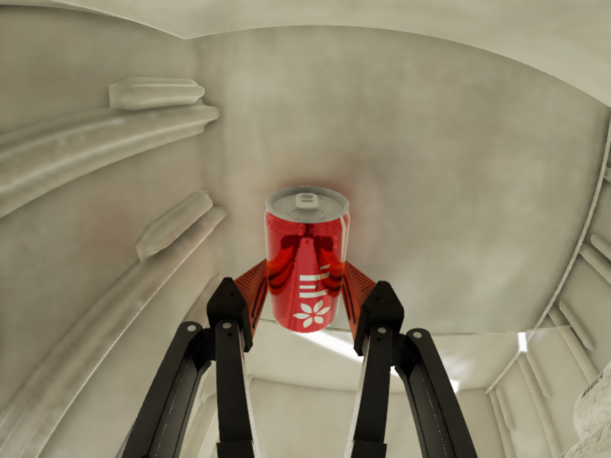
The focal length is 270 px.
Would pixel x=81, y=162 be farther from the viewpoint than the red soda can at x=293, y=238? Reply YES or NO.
NO
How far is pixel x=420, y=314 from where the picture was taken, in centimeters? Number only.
25.6
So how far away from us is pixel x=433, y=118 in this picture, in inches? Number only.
6.8
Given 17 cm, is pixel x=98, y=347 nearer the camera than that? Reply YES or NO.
YES
